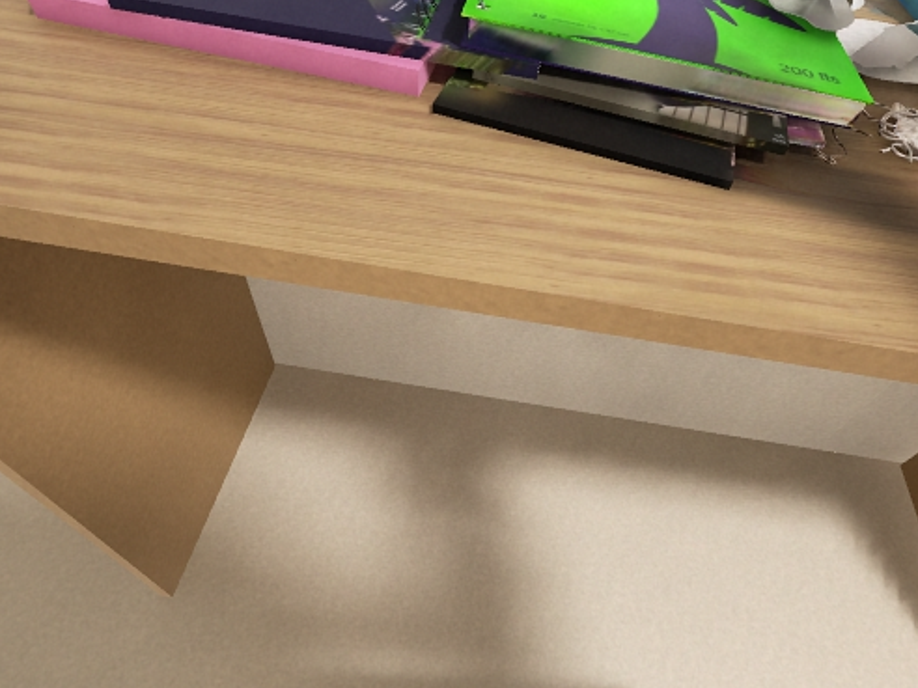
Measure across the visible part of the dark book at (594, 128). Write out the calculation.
Actual size ≈ 14.5 cm
Endpoints: (442, 88), (732, 166)
Size in pixels = √((732 - 442)² + (166 - 88)²) = 300 px
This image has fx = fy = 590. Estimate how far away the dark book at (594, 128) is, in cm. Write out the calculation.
Depth = focal length · actual size / size in pixels = 590 · 14.5 / 300 = 28.5 cm
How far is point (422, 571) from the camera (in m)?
0.87
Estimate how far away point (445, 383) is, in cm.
104.9
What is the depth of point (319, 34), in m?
0.28
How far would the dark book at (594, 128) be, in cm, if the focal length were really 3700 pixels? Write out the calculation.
Depth = focal length · actual size / size in pixels = 3700 · 14.5 / 300 = 178.8 cm
